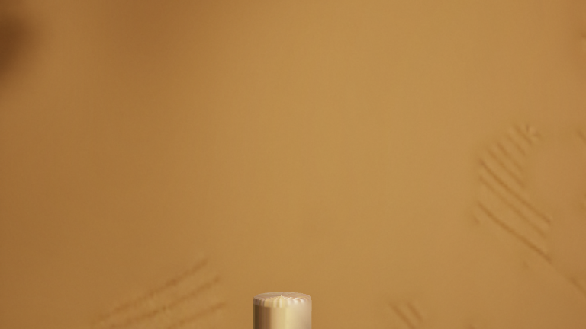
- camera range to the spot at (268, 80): 0.206 metres
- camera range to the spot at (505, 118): 0.210 metres
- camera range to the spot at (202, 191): 0.202 metres
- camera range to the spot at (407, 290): 0.204 metres
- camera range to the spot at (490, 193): 0.208 metres
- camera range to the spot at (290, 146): 0.205 metres
